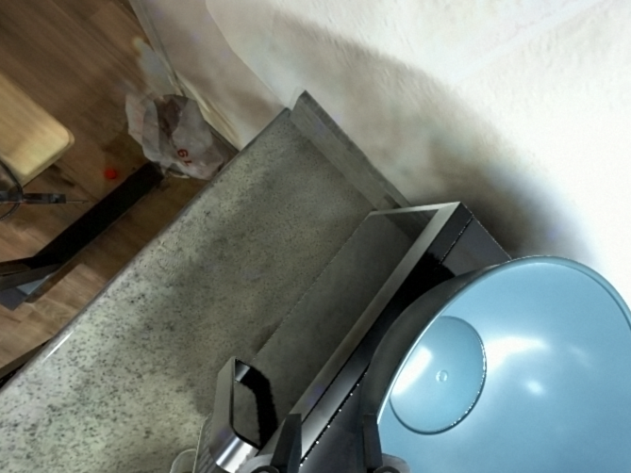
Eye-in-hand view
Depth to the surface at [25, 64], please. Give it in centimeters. Depth: 121.5 cm.
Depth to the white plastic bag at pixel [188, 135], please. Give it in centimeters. Depth: 105.2 cm.
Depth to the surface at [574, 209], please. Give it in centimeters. Depth: 25.8 cm.
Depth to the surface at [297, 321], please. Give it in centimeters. Depth: 46.8 cm.
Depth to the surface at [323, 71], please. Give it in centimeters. Depth: 38.9 cm.
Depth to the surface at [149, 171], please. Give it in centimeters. Depth: 122.8 cm.
